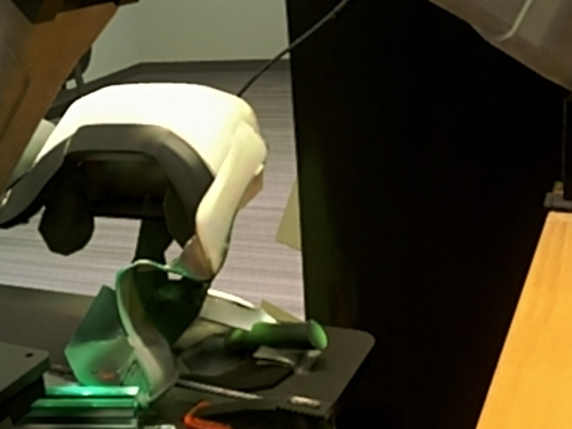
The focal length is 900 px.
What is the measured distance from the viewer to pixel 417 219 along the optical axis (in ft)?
3.765

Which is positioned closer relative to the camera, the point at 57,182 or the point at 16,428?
the point at 16,428

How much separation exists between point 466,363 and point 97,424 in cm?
69.4

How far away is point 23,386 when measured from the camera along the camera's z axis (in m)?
0.597

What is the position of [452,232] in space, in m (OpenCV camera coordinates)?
(0.205, 0.022, 1.146)

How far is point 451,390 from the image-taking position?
4.009ft

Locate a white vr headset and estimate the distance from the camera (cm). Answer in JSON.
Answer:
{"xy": [93, 147], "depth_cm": 63.7}

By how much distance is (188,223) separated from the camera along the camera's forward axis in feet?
2.085

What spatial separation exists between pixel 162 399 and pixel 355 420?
0.648m

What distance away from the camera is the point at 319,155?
1.136 metres

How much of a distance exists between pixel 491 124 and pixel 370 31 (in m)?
0.181

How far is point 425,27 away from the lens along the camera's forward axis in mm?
1066

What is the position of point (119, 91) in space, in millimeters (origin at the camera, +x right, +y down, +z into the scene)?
(-130, -96, 687)

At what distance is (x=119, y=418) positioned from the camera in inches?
24.32

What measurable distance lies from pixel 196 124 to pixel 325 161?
507 millimetres

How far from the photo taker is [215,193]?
0.587m
